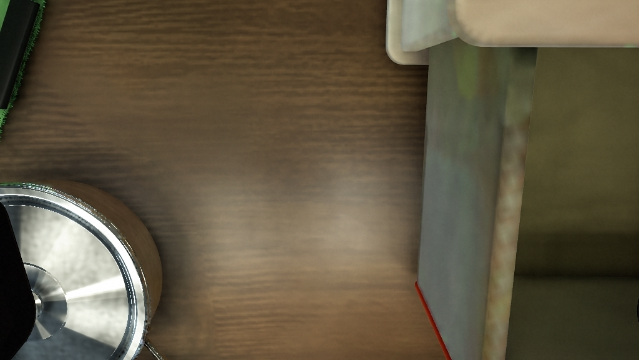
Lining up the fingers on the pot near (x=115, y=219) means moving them 9.0 centimetres left and 5.5 centimetres down.
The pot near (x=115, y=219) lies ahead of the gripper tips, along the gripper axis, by 9.9 centimetres.
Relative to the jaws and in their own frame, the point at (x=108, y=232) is 8.6 centimetres left, 5.3 centimetres down and 8.5 centimetres forward.
